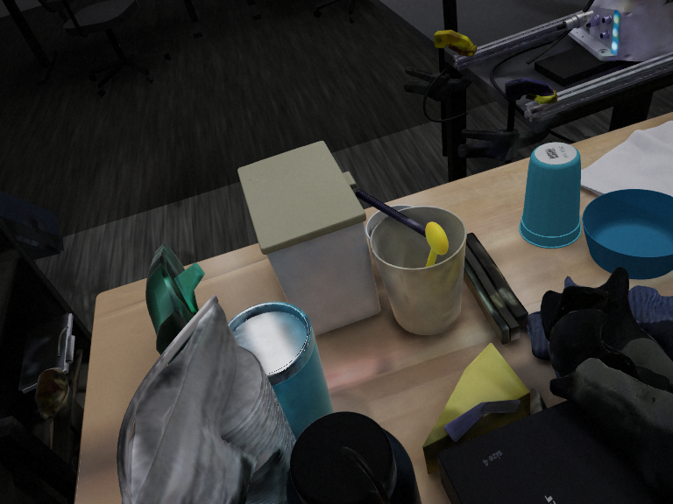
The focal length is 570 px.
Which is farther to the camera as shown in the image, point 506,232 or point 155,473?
point 506,232

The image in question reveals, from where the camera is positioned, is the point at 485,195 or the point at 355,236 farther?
the point at 485,195

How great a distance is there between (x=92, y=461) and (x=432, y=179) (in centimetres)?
214.0

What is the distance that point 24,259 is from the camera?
1367mm

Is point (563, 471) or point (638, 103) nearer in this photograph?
point (563, 471)

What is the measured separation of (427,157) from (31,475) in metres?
2.11

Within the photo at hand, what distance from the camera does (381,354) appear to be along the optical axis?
0.64m

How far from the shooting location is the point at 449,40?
119.0cm

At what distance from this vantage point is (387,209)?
61.5cm

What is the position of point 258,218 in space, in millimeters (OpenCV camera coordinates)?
(-84, -36, 607)

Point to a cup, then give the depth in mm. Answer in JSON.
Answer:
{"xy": [418, 297], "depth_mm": 593}

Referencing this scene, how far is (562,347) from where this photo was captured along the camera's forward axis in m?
0.50

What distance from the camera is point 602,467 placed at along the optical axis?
17.64 inches

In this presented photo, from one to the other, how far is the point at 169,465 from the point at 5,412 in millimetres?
1485

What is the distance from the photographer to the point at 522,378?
0.58 meters

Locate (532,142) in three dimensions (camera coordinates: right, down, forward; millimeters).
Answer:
(366, -205, 1062)

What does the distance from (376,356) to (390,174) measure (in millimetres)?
2084

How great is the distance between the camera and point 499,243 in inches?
28.74

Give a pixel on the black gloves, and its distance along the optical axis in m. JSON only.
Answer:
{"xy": [619, 388], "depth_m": 0.437}

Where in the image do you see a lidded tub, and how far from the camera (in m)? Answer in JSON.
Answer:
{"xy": [301, 187], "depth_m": 0.632}
